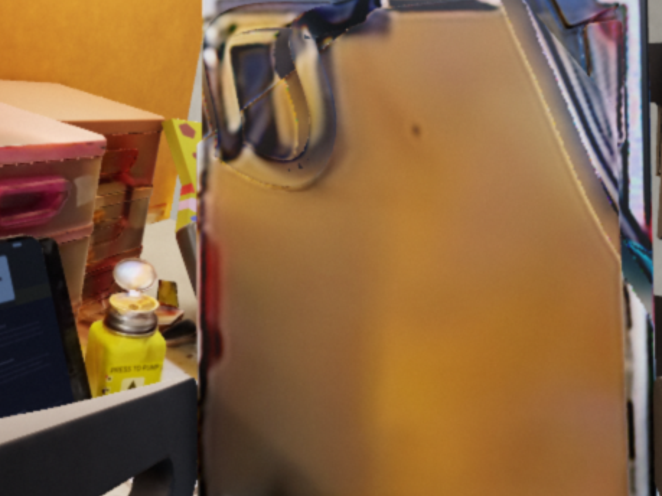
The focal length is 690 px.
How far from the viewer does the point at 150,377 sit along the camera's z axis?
570 millimetres

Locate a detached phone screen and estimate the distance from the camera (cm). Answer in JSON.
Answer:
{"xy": [501, 62], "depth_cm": 11.1}

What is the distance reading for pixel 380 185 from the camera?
0.111 metres

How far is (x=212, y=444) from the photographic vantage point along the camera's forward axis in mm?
111

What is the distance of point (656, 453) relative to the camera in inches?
4.10

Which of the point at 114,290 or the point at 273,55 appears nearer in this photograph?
the point at 273,55

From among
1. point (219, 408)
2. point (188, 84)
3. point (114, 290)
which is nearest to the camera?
point (219, 408)

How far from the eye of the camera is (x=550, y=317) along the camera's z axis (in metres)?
0.107

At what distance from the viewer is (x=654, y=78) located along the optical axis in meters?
0.231

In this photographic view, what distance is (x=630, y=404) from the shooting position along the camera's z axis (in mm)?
106

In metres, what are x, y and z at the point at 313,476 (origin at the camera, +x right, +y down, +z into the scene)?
(-0.002, 0.037, 0.109)

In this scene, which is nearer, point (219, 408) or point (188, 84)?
point (219, 408)

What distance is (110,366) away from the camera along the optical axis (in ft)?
1.797

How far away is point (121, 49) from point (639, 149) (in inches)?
35.22

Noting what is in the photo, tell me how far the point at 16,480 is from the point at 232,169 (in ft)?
0.203

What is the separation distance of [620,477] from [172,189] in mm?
1089

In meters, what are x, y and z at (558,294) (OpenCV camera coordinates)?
(0.037, 0.008, 0.107)
